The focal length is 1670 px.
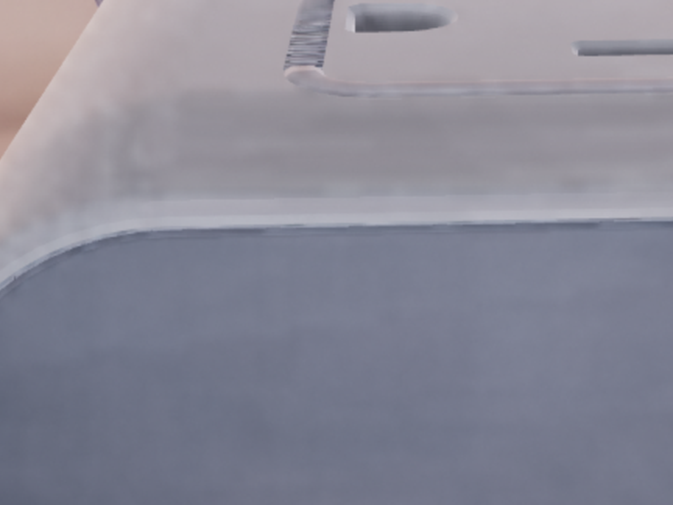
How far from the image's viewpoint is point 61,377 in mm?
70

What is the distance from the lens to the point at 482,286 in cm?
6.8

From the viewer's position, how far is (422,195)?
6.7cm

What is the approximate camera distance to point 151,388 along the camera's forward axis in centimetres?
7.0

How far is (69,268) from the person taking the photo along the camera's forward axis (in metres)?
0.068

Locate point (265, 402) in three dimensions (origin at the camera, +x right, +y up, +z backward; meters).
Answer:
(-0.003, -0.006, -0.070)

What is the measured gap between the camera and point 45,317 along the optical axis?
69 mm

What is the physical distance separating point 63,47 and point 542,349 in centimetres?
20.3

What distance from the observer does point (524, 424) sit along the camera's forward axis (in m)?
0.070

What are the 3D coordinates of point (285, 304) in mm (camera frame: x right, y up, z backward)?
(-2, -2, -68)

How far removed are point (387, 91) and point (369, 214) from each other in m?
0.011

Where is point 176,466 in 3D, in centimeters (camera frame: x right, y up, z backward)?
(-0.7, -0.9, -7.2)

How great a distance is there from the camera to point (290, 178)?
0.224 ft

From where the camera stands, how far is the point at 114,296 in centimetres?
6.9
